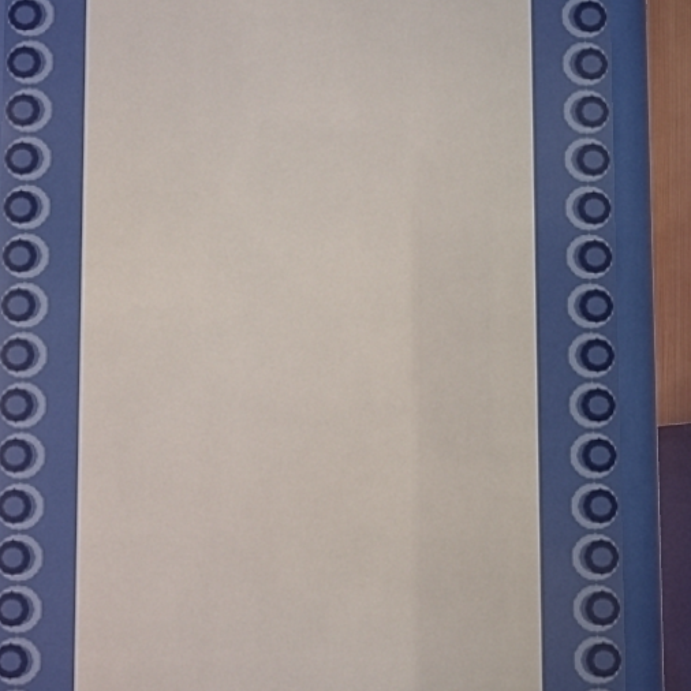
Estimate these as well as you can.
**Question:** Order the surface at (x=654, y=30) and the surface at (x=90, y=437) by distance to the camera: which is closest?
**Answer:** surface at (x=90, y=437)

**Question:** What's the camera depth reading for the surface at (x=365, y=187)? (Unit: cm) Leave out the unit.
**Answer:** 5.0

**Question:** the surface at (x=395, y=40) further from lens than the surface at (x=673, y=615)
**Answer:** No

